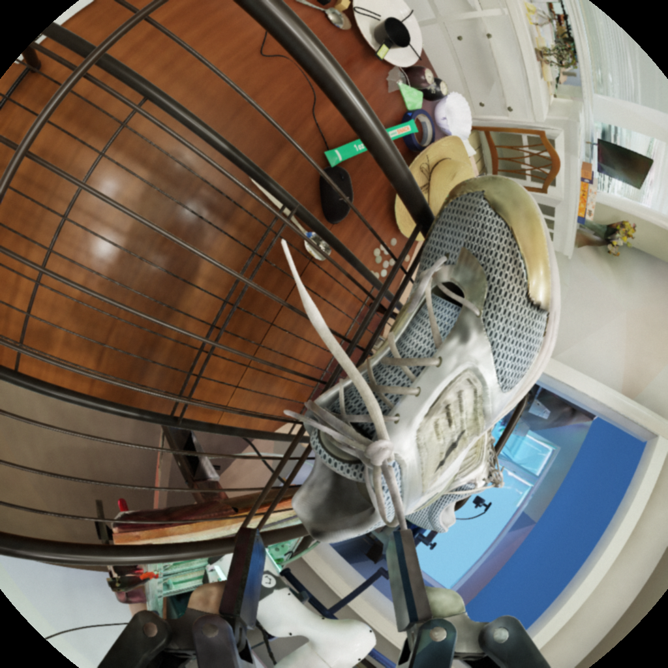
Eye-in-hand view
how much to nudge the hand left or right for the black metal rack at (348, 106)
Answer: right 0.9cm
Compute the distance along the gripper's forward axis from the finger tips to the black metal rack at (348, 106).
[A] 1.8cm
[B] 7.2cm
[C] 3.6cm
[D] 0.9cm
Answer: [B] 7.2cm
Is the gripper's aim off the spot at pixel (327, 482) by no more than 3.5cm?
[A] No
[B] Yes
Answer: [A] No
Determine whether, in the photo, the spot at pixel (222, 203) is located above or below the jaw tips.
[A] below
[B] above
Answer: [B] above
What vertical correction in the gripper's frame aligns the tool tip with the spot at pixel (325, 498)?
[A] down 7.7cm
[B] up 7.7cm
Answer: [A] down 7.7cm
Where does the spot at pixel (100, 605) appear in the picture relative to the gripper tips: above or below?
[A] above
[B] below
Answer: [B] below
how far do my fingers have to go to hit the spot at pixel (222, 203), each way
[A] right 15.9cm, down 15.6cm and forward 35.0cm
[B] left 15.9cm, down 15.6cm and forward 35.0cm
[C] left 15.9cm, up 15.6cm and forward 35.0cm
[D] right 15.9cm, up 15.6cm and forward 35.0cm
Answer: [C] left 15.9cm, up 15.6cm and forward 35.0cm
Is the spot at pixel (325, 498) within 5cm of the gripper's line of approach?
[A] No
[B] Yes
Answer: [A] No
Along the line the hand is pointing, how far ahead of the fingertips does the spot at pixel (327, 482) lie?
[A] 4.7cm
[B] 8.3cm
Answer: [B] 8.3cm
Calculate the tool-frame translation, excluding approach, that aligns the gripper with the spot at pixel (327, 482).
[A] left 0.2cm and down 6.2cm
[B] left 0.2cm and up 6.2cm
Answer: [A] left 0.2cm and down 6.2cm
